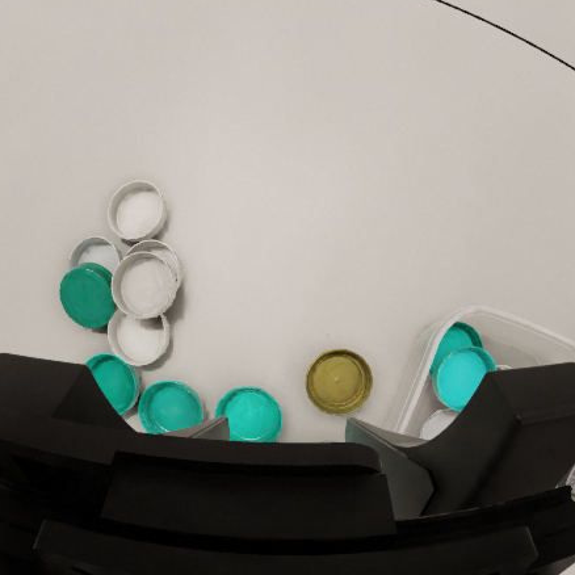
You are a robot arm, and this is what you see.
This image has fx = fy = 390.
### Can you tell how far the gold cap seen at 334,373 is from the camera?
23.8 cm

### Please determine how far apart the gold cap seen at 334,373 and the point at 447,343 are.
7.6 cm

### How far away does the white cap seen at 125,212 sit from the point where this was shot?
24.9 cm

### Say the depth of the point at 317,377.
23.7 cm

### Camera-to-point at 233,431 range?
23.4 cm

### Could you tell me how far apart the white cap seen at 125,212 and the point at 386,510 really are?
25.7 cm

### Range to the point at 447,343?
23.7 cm

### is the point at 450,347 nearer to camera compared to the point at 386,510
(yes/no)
no

